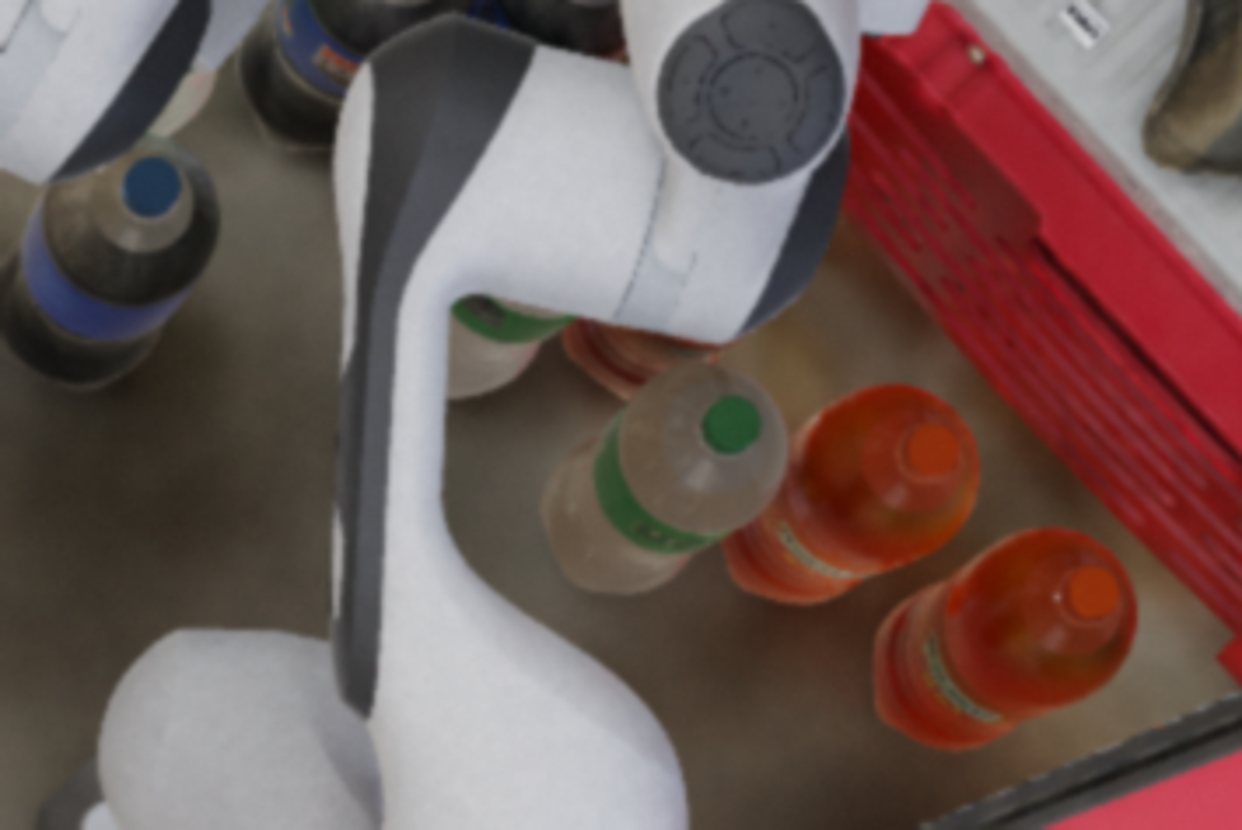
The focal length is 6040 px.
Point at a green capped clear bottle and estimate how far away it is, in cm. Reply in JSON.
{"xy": [680, 502], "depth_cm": 320.1}
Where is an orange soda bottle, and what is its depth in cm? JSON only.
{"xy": [991, 656], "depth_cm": 325.1}
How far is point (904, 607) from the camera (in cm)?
345.4
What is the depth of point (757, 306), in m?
2.258
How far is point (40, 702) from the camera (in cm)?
337.1
